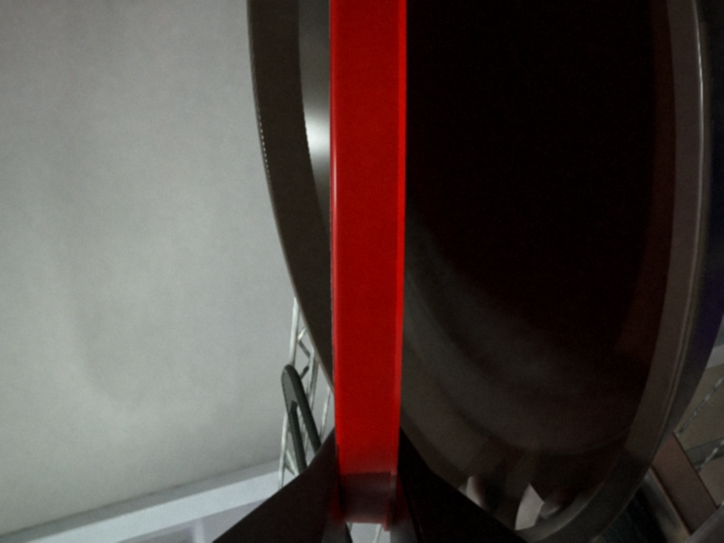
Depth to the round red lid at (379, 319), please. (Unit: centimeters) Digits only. 11.6
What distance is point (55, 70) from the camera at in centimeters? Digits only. 60.9
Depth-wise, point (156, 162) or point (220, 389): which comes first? point (156, 162)
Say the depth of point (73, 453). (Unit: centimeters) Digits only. 85.7
